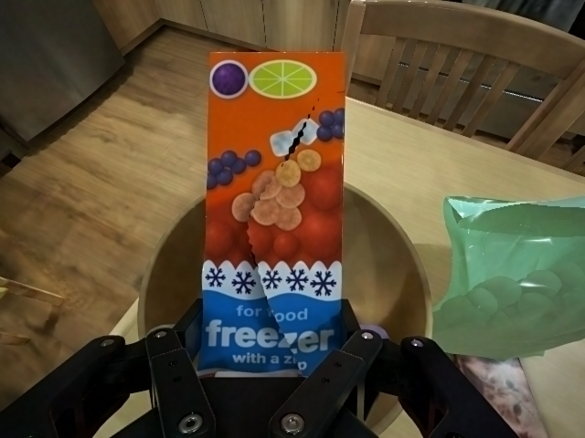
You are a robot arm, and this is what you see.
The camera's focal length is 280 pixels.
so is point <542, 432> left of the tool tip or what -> no
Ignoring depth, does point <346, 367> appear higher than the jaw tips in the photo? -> no
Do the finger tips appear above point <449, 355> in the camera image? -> yes
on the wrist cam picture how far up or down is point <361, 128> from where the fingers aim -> up by 18.1cm
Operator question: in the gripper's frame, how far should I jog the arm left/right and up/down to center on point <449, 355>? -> right by 20.5cm and down by 13.3cm
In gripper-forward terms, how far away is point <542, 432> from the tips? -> 10.2cm
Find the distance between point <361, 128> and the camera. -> 52.2cm
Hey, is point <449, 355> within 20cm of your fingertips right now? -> no
